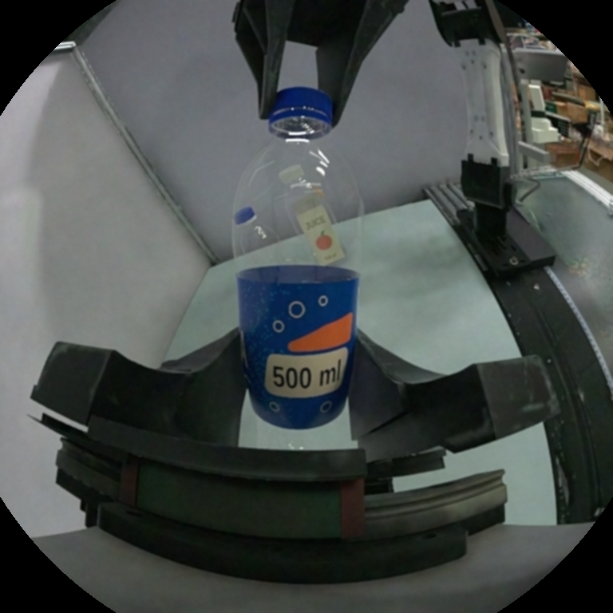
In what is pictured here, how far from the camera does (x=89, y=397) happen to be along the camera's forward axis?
0.026 meters

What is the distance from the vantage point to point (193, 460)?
2.3 centimetres

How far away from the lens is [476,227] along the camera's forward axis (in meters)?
0.348

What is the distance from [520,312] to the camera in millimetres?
267

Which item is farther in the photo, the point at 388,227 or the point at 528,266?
the point at 388,227

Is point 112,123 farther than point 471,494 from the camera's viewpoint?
Yes

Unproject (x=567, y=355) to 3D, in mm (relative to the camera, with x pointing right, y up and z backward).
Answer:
(342, -64, -192)

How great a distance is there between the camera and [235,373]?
0.356 feet

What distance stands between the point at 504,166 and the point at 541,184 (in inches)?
16.93

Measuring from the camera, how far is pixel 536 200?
1.250ft

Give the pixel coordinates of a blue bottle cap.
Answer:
(294, 99)

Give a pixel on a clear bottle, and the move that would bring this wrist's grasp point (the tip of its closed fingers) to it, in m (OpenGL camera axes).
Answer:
[300, 378], offset (0.002, -0.024, 0.039)

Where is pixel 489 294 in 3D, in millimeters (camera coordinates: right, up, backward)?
(283, 18, -311)

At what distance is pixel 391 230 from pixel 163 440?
56.8 centimetres

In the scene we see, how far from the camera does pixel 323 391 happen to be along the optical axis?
106 mm

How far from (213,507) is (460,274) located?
44.2 centimetres

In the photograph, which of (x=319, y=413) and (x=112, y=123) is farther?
(x=112, y=123)

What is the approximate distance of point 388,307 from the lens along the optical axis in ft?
1.257

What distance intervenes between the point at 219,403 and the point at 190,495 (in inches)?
2.68
